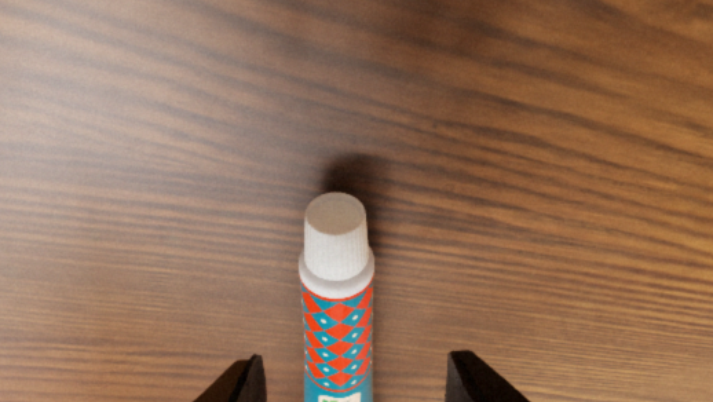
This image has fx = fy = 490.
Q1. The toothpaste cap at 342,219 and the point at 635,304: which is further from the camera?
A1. point at 635,304

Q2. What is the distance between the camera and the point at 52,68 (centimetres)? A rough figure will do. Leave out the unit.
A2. 11

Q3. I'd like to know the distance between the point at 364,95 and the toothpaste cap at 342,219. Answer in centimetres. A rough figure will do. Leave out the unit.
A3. 3

